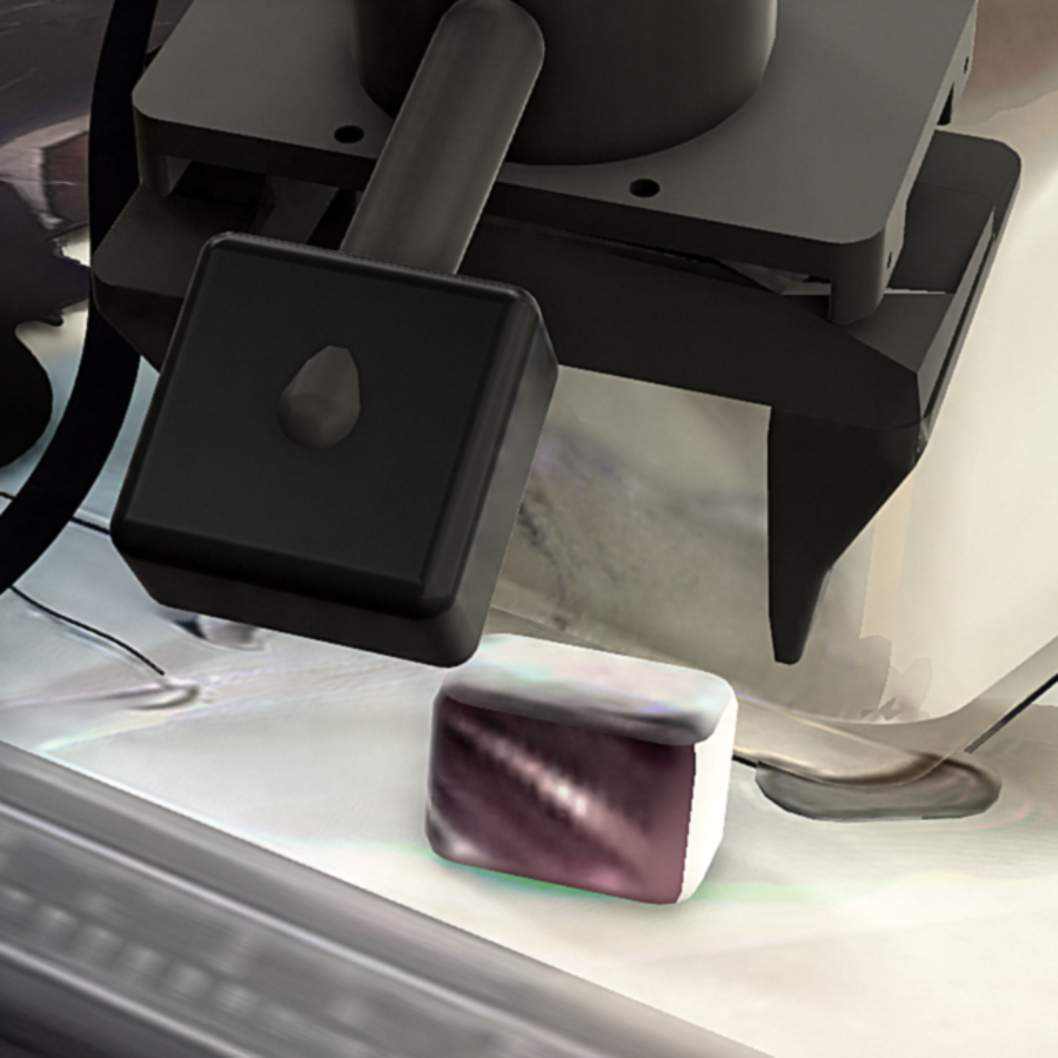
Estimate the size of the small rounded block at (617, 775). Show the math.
True size ≈ 5.0 cm
Opposite edges: (430, 739), (727, 797)
Size in the image = √((727 - 430)² + (797 - 739)²) = 303 px
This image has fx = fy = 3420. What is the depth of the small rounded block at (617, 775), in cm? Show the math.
Distance from the camera = focal length × true size / size in the image = 3420 × 5.0 / 303 = 56.4 cm
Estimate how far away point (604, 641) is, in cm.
65.0
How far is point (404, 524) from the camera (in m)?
0.383
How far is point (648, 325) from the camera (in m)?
0.447
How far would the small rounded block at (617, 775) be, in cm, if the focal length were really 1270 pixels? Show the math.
Distance from the camera = focal length × true size / size in the image = 1270 × 5.0 / 303 = 21.0 cm
